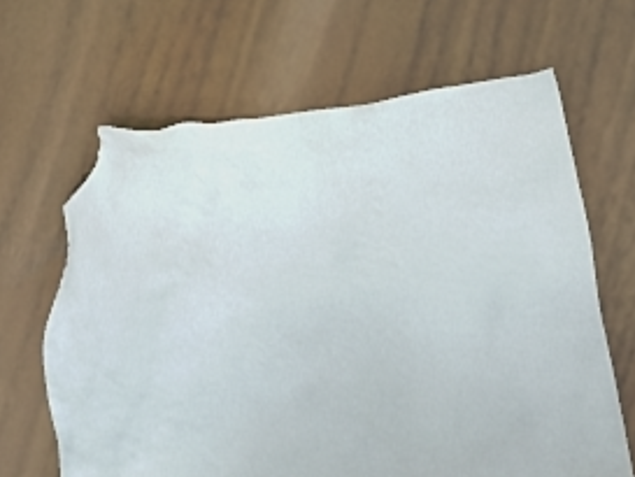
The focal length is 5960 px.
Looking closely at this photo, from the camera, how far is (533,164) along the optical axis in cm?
155.9

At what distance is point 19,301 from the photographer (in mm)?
1558

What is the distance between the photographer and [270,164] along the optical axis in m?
1.563

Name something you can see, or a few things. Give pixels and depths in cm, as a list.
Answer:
- white paper (408, 336): 155.1 cm

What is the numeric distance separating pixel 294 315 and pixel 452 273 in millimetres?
43

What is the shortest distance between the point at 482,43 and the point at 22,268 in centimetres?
13.5

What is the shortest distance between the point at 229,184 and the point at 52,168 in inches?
1.85

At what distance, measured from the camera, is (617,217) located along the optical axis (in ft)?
5.109

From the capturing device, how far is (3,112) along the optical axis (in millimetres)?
1571

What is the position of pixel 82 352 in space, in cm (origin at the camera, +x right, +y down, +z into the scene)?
(-6.1, 3.0, 155.4)

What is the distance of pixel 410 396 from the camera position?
1.547 metres

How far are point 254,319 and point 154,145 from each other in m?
0.052

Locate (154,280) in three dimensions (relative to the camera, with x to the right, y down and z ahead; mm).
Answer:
(-43, 11, 1557)

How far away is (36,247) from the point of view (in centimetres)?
156.2

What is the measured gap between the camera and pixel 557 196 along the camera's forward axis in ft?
5.103
